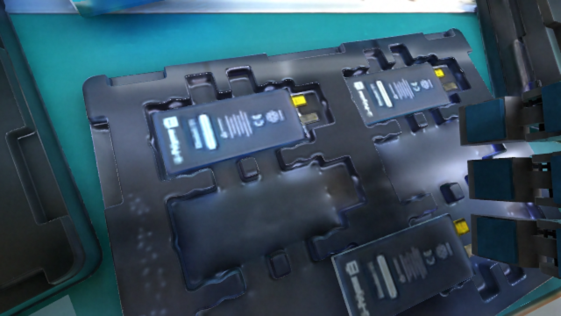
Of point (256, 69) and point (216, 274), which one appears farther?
point (256, 69)

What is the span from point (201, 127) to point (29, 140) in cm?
9.4

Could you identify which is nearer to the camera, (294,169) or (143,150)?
(143,150)

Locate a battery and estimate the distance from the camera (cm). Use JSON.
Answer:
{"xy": [408, 258], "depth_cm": 16.5}

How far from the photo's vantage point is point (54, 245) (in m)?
0.127

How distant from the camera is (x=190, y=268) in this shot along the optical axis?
5.74 inches

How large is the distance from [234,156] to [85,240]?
9.4 centimetres

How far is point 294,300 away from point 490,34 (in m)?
0.351

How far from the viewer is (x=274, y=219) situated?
16.5 centimetres

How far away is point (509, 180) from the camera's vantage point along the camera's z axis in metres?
0.136

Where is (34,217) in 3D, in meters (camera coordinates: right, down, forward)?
(-0.125, 0.030, 0.128)

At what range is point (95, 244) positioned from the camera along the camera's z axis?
5.82 inches

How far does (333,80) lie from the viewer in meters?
0.201

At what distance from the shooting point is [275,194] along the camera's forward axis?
17.0 centimetres

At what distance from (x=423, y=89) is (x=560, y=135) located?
12.2 cm

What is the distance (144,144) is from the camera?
153 millimetres

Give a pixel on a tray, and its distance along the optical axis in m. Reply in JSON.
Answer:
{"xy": [492, 45], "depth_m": 0.284}

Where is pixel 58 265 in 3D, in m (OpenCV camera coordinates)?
(-0.110, 0.053, 0.125)

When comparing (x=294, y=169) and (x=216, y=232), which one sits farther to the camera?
(x=294, y=169)
